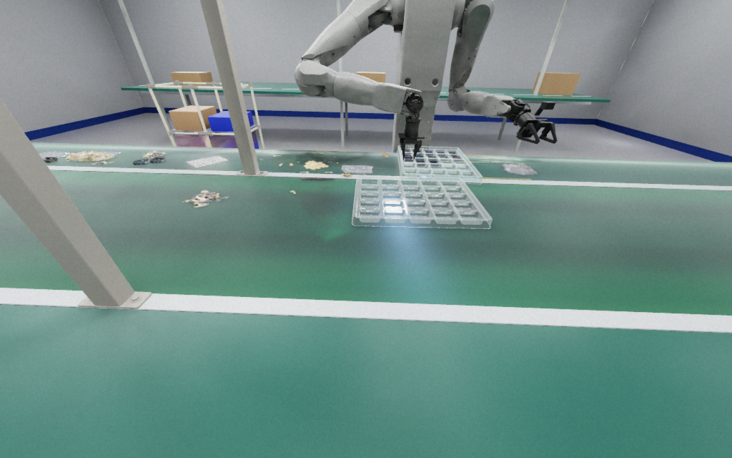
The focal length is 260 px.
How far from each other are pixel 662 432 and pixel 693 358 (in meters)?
0.176

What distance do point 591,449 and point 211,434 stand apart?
0.465 meters

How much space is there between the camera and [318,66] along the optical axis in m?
0.978

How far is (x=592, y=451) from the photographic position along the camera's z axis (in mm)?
309

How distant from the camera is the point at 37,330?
43.0 centimetres

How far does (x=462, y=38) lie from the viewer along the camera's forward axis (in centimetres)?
114.3

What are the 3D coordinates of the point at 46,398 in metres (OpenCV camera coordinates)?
(-0.431, 0.229, 0.345)

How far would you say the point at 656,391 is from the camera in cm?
36.7

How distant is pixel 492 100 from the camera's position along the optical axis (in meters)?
1.150

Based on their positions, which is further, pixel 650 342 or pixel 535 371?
pixel 650 342

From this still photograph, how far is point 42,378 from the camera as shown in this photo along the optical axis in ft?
1.204

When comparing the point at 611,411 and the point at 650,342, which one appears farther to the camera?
the point at 650,342

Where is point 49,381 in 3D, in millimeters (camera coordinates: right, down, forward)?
(-448, 216, 363)

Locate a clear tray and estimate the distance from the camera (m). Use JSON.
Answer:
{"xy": [401, 207], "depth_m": 0.803}

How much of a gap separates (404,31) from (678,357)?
47.77 inches

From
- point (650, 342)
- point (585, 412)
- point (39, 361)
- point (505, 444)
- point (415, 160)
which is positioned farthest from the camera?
point (415, 160)

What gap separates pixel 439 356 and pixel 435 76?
1.115 m

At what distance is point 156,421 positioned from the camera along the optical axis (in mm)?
327
